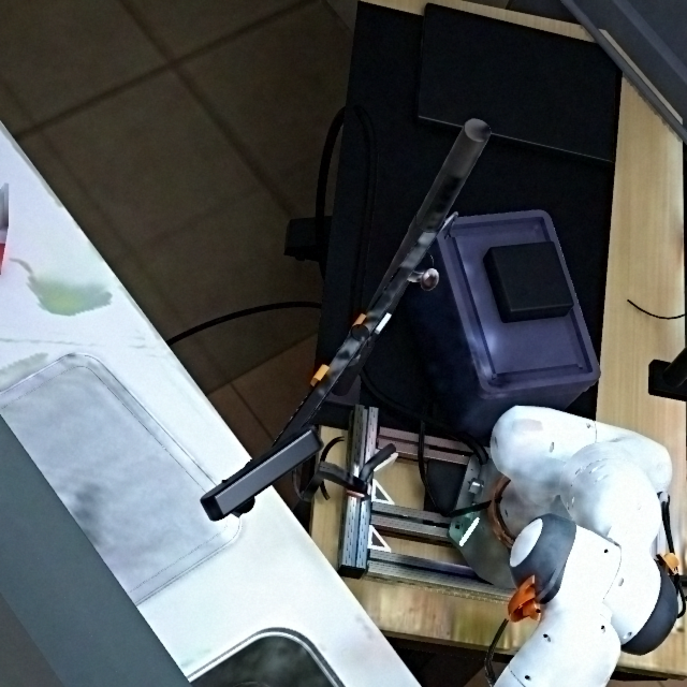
(1) Quick one: depth of the black rectangular slab at (x=555, y=93) in feet? Answer in a sentence.
Solution: The black rectangular slab at (x=555, y=93) sits about 10.9 feet away.
(2) What's the depth to the small black box at (x=517, y=294) in feet? Tell me briefly.
Solution: Roughly 9.2 feet from the viewpoint.
(3) Pick the nearer of point (x=461, y=259) and point (x=542, y=111). Answer in a sentence.
Solution: The closer one is point (x=461, y=259).
(4) Distance of point (x=395, y=218) from the lens in feet? Tell me briefly.
Solution: Around 10.3 feet.
(5) From the viewpoint of this shot, is point (x=353, y=631) under 3.9 feet away? (yes/no)
Solution: No.
(6) Tell me the distance between the camera and point (x=203, y=442). [feet] Tell me briefly.
Solution: Approximately 8.7 feet.
(7) Give an estimate of the distance between the black rectangular slab at (x=555, y=93) and the small black box at (x=517, y=294). [feet] Answer in a sentence.
Solution: It's about 2.1 feet.
(8) Work out how far point (x=208, y=429) is from the camera's viewpoint. [feet] Answer in a sentence.
Solution: I'd say 8.8 feet.
